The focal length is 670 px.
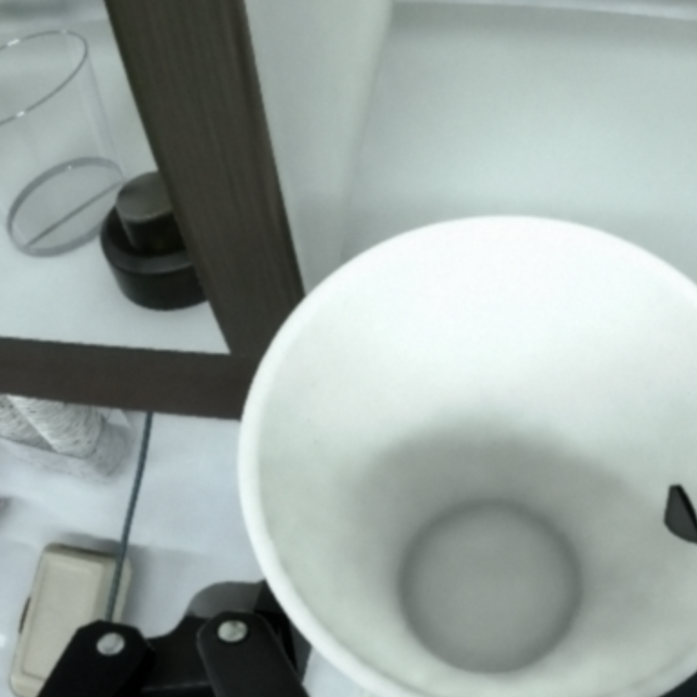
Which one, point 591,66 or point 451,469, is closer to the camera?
point 451,469

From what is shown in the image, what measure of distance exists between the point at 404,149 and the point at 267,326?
0.457 ft

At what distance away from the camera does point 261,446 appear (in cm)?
10.5

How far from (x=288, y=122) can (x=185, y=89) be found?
0.04 meters

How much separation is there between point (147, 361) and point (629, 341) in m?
0.21

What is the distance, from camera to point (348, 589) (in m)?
0.13

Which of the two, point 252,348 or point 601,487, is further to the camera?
point 252,348

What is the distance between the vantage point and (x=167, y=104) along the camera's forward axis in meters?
0.17

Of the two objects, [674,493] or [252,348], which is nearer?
[674,493]

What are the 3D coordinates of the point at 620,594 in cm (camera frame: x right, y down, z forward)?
(6.2, 6.0, 14.4)

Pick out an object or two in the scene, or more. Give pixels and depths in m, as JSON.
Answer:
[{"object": "clear container", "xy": [47, 120], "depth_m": 0.260}]

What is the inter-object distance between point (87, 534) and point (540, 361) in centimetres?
94.4

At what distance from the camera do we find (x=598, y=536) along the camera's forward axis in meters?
0.17

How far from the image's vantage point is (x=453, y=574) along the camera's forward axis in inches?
7.52

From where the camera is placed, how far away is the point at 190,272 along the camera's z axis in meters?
0.27

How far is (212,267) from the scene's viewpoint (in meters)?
0.23

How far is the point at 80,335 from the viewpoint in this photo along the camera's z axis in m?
0.29

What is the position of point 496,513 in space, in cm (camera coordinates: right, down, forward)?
(4.5, 5.1, 20.0)
